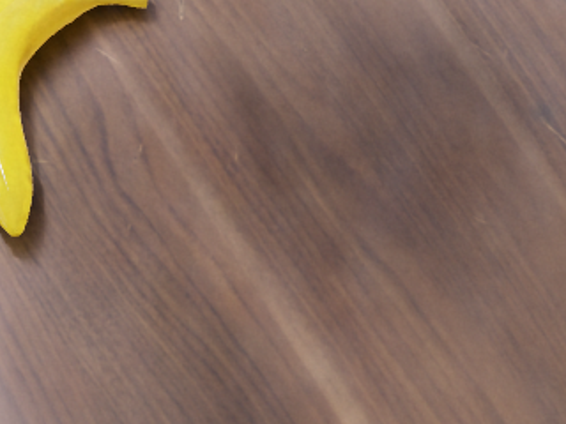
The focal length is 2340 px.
the point at (342,368) depth estimate (cm) = 123
range to the point at (344,401) (cm) = 122
the point at (121,419) observed depth (cm) = 120
the point at (296,414) z-depth (cm) = 121
